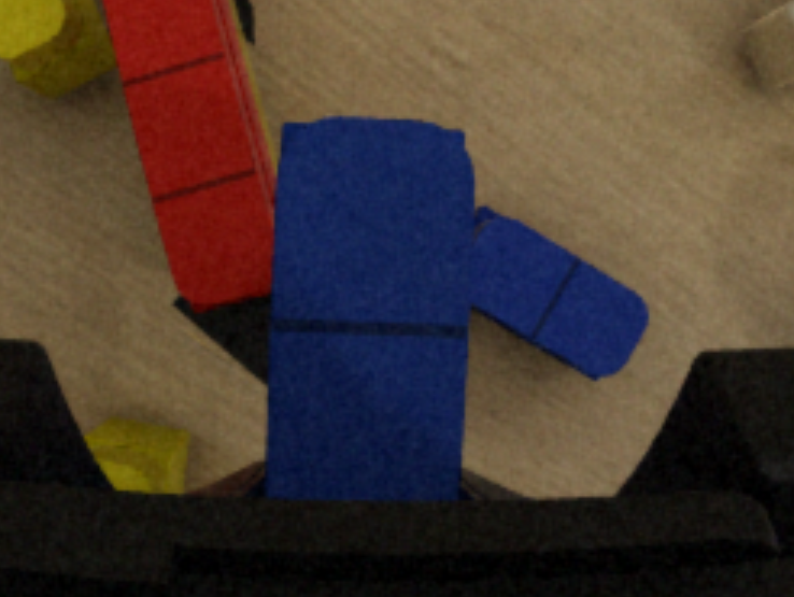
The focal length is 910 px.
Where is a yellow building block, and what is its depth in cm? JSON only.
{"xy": [62, 46], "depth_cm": 28.3}
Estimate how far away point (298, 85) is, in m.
0.330
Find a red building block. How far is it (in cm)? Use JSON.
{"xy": [230, 159], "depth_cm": 23.2}
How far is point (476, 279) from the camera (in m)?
0.269
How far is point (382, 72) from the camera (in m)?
0.331
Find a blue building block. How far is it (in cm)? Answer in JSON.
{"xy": [363, 295], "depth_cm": 12.9}
